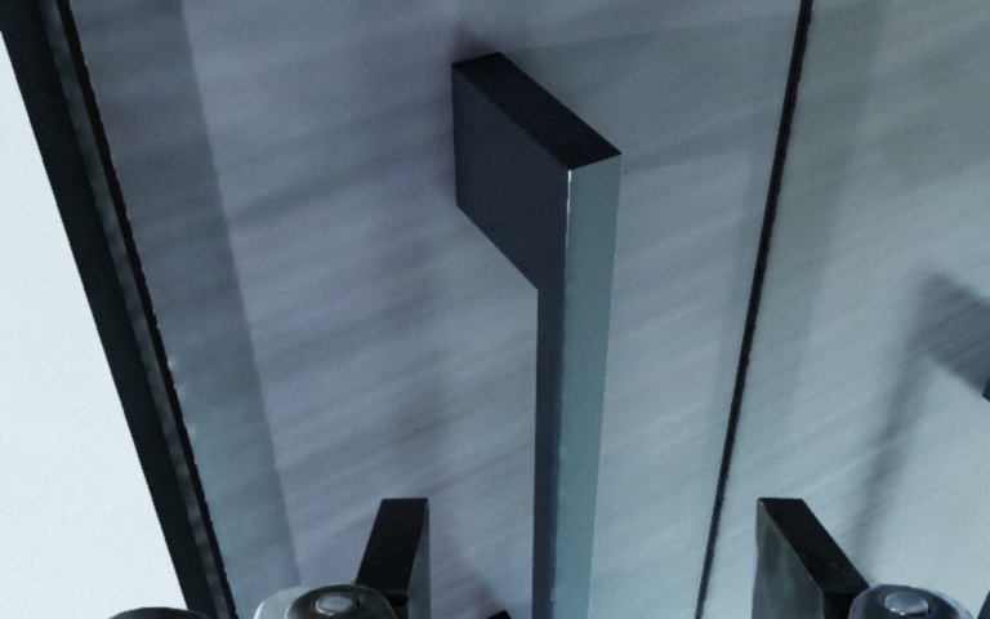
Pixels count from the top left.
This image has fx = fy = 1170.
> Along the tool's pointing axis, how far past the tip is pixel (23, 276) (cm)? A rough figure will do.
1
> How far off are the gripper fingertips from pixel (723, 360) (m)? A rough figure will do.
0.16
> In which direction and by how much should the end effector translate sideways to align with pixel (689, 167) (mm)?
31 right
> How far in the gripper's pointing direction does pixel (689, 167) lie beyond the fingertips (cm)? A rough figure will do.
10
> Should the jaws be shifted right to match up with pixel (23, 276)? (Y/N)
N
